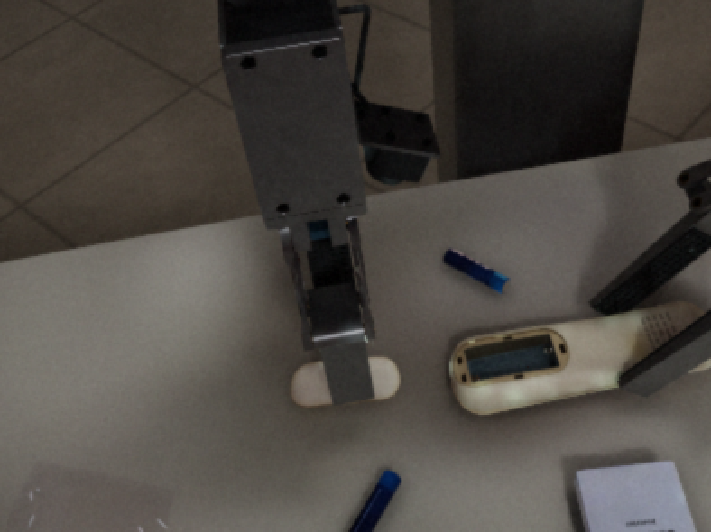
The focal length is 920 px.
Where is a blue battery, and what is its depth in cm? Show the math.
Position in the image: (498, 282)
Edge pixels: (445, 254), (508, 287)
Span in pixels = √((508 - 445)² + (287 - 254)²) = 71 px
Real span ≈ 4.4 cm
Distance = focal length · real span / span in pixels = 920 · 4.4 / 71 = 57.0 cm
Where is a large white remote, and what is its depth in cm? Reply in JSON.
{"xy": [630, 507], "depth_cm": 43.5}
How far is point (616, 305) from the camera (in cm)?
51.0
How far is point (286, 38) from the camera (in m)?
0.296
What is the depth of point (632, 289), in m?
0.502
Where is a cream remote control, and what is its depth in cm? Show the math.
Position in the image: (558, 350)
Edge pixels: (573, 321), (585, 392)
Span in pixels = √((585 - 573)² + (392 - 321)²) = 72 px
Real span ≈ 4.1 cm
Distance = focal length · real span / span in pixels = 920 · 4.1 / 72 = 52.4 cm
